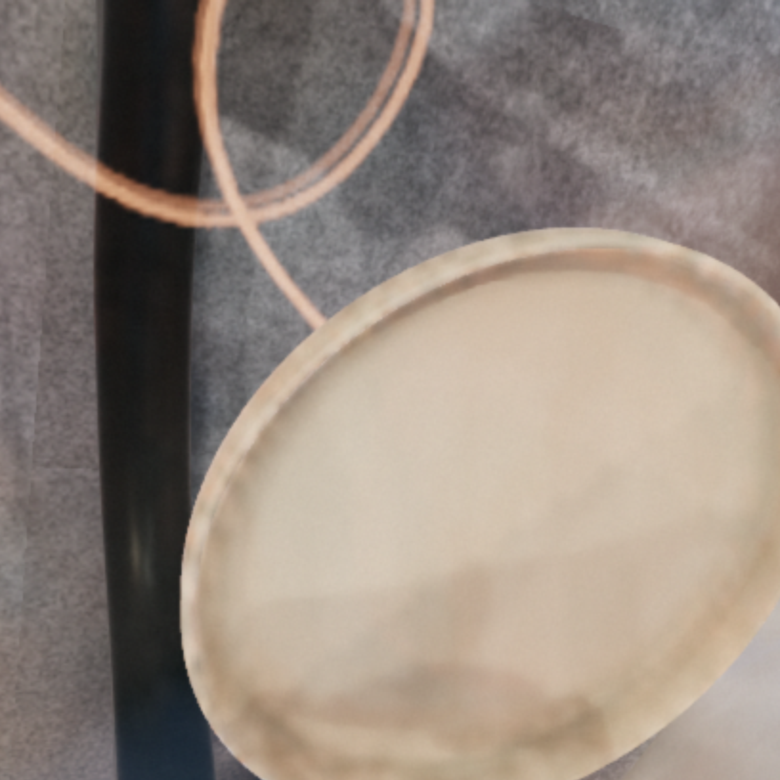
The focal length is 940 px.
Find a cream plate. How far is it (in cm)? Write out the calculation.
Location: (486, 612)
Endpoints: (249, 770), (744, 275)
Size in the image = √((744 − 249)² + (770 − 275)²) = 700 px
Physical size ≈ 19.6 cm
Distance = focal length × physical size ÷ size in the image = 940 × 19.6 ÷ 700 = 26.3 cm
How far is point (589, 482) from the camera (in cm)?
28.1
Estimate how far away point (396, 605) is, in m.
0.278
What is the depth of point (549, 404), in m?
0.262
